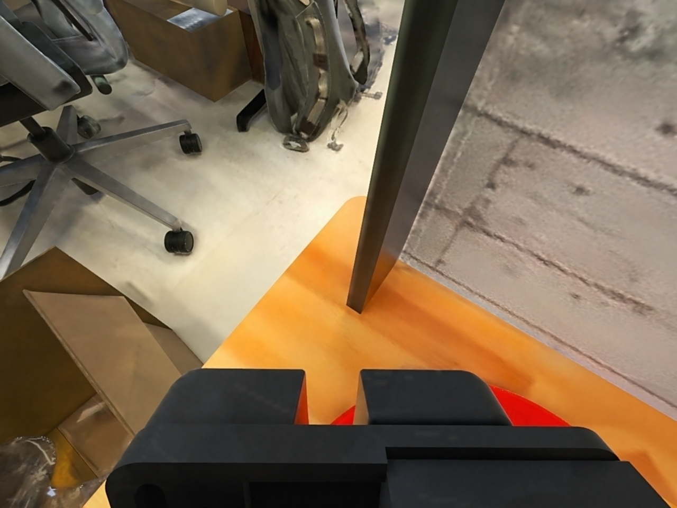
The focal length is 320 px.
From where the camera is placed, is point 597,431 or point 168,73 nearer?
point 597,431

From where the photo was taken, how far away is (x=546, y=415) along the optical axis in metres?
0.158

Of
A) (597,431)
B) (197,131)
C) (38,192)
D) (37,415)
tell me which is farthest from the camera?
(197,131)

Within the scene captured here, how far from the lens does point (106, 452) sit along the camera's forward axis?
0.640m

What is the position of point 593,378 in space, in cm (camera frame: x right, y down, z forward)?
(14.9, 7.3, 18.8)

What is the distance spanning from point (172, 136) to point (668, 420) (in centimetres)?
131.7

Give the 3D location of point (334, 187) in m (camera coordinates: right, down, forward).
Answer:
(-0.013, -0.214, 1.023)

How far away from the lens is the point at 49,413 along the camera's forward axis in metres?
0.624

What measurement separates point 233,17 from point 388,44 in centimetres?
71.8

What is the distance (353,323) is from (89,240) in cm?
99.7

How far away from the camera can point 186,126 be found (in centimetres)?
101.8

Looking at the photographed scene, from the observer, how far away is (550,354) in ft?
0.636

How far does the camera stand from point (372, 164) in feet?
3.540

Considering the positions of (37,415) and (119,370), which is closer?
(119,370)

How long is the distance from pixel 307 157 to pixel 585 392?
1.022 meters

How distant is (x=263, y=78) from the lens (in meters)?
1.262

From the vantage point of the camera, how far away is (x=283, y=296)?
0.678 feet
